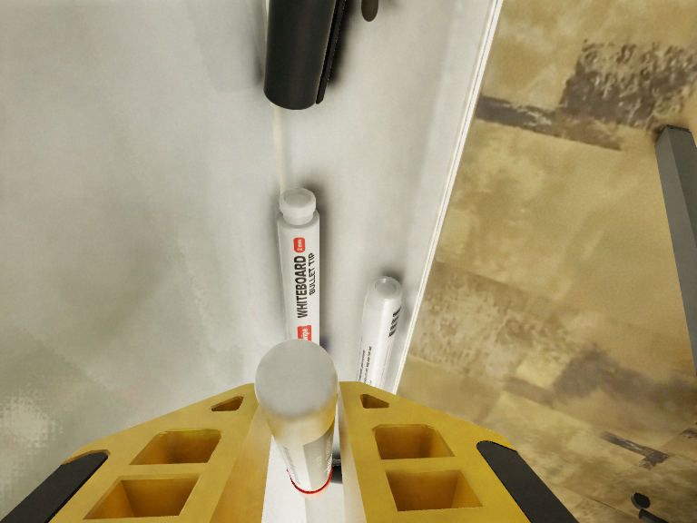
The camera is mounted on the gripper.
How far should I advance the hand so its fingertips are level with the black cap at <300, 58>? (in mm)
Roughly 51 mm ahead of the tips.
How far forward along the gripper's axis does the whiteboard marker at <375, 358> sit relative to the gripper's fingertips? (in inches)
I'd say 2.9 in.
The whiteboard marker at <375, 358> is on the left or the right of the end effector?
It's right for the whiteboard marker at <375, 358>.
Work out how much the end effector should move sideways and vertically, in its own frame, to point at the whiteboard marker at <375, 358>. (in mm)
It's 27 mm to the right and 54 mm down in the gripper's frame.
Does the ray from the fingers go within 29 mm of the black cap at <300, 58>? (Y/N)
N
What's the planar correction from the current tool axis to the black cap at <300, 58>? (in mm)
In the tool frame, pointing the fingers straight at the black cap at <300, 58> calls for a shift of 1 mm to the right and 68 mm up.
